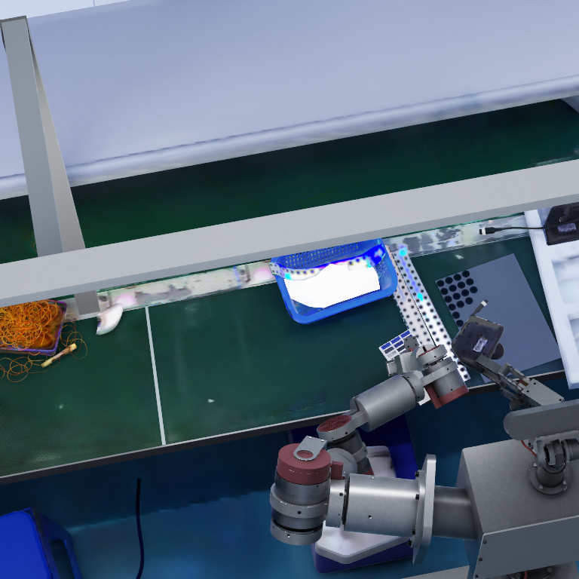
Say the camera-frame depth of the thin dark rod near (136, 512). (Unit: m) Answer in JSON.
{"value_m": 4.67}
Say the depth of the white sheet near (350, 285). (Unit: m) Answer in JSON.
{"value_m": 4.30}
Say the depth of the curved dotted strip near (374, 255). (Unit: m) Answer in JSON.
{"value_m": 4.27}
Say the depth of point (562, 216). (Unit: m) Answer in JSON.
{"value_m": 4.32}
